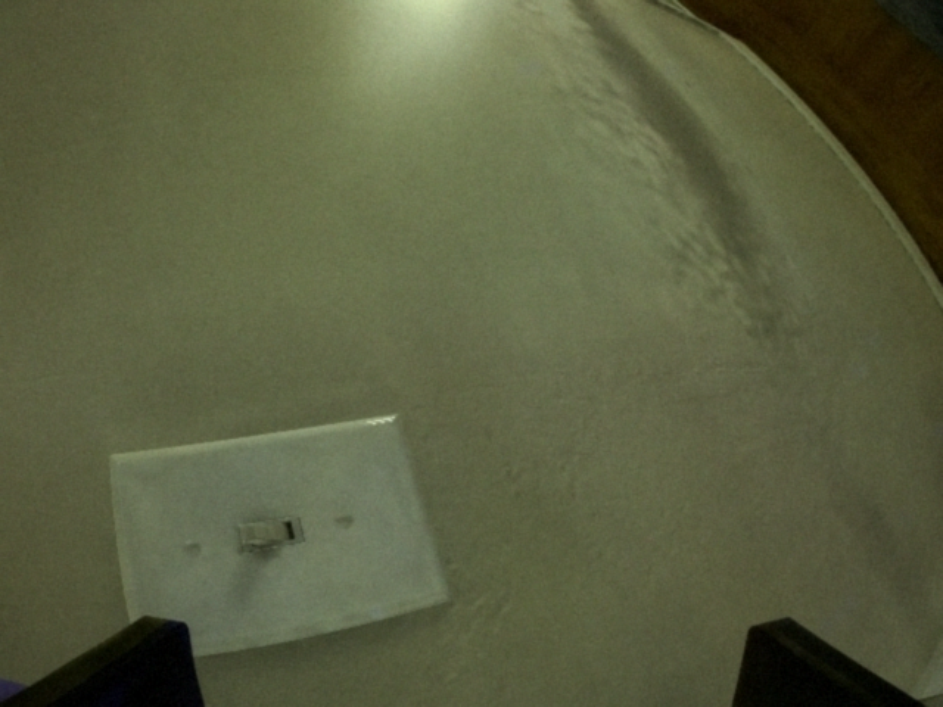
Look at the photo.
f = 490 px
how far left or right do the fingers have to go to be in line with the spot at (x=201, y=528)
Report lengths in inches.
3.9 inches to the left
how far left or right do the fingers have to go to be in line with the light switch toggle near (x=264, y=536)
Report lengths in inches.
2.9 inches to the left
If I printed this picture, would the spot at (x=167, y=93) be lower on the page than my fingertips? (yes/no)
no
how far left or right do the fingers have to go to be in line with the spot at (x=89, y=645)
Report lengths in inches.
5.5 inches to the left
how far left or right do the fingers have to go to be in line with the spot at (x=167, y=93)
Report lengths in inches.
8.4 inches to the left
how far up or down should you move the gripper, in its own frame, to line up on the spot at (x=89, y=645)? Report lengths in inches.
2.0 inches down
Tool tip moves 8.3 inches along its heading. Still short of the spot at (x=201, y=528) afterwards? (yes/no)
no
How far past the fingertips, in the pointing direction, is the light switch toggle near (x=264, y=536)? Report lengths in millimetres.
~86 millimetres
